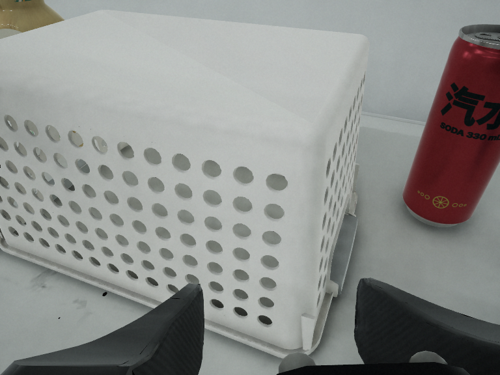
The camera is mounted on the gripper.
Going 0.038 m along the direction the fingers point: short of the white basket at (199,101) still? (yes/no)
Yes.
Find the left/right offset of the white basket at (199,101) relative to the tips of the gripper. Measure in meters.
Left by 0.032 m.
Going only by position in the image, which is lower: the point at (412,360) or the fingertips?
The point at (412,360).
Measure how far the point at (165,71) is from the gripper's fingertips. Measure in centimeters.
Approx. 13.5 cm.
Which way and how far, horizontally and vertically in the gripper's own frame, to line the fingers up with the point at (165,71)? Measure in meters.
Left by 0.054 m / up by 0.092 m.
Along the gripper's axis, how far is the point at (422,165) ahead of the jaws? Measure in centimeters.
Approx. 16.9 cm.
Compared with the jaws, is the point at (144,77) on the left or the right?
Left.
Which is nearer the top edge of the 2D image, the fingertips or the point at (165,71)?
The point at (165,71).
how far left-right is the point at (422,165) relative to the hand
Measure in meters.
Right by 0.127 m.
